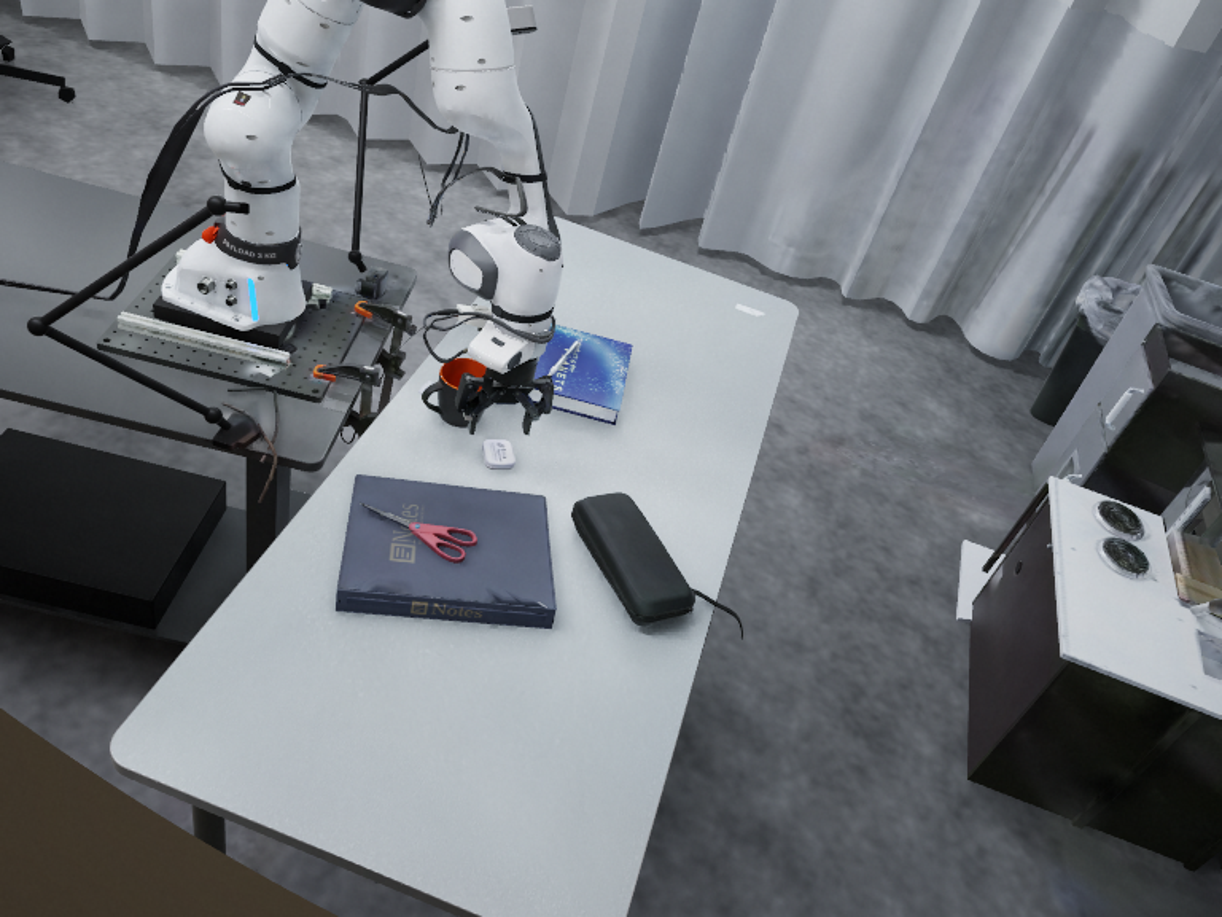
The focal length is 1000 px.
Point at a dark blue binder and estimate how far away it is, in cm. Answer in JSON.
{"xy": [385, 564], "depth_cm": 136.2}
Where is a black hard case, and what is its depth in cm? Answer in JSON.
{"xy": [649, 597], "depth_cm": 139.4}
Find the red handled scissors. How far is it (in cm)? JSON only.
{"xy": [424, 530], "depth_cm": 142.4}
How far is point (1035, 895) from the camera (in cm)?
212.8
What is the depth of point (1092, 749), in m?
2.148
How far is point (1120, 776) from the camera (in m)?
2.162
